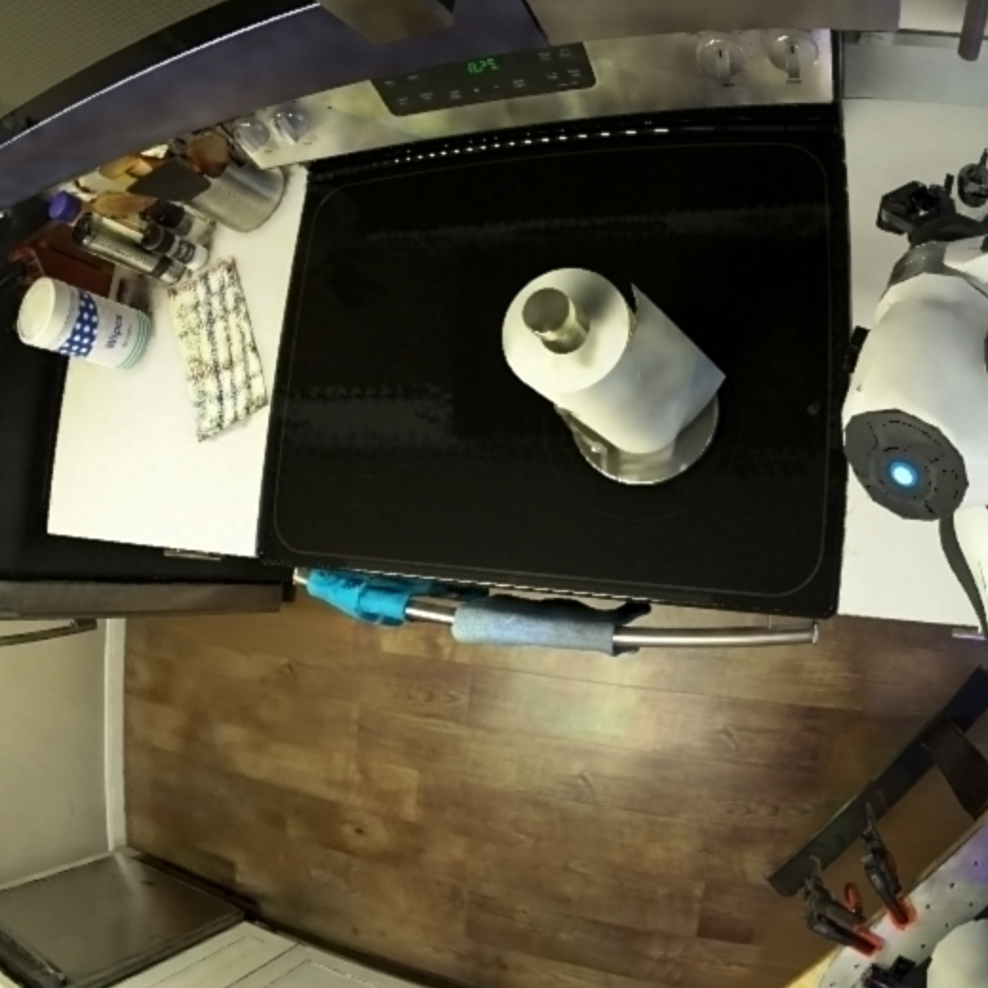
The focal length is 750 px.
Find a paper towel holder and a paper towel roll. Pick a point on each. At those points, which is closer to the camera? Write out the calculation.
Paper towel holder: pixel (682, 459), depth ≈ 79.5 cm
Paper towel roll: pixel (625, 395), depth ≈ 59.6 cm
Comparison: 59.6 < 79.5
Closer to the camera: paper towel roll
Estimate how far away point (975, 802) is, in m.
0.933
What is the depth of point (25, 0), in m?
0.218
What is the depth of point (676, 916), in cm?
167.3
